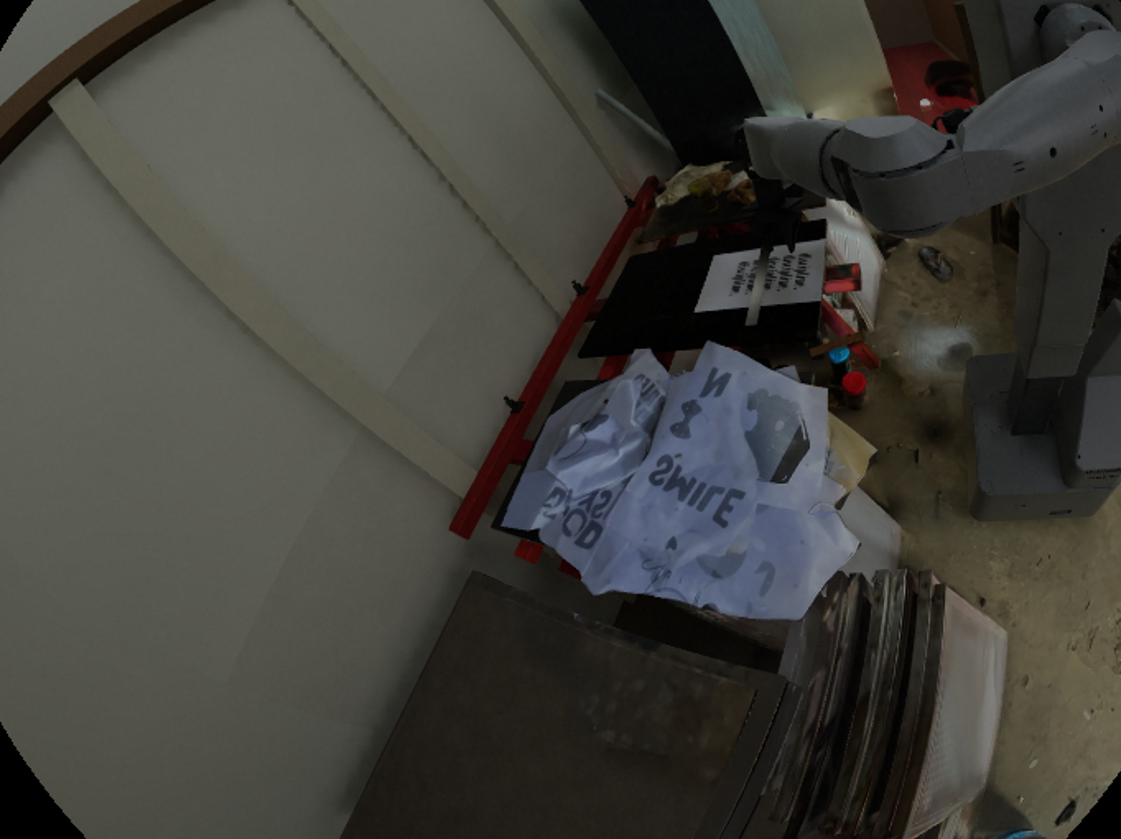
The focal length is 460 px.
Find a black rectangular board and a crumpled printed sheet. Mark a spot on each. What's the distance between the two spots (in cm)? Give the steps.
Black rectangular board: pixel (692, 209), depth ≈ 133.8 cm
Crumpled printed sheet: pixel (595, 441), depth ≈ 86.8 cm
Gap in the image plane ≈ 73.7 cm
Depth gap = 133.8 - 86.8 = 47.0 cm
Straight-line distance = √(gap in the image plane² + depth gap²) = √(73.7² + 47.0²) = 87.4 cm
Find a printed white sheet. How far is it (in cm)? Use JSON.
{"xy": [746, 556], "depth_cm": 59.1}
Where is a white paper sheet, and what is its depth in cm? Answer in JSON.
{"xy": [799, 277], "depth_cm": 89.2}
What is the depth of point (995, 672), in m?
0.631
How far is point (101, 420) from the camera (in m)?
0.495
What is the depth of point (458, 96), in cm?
108.3
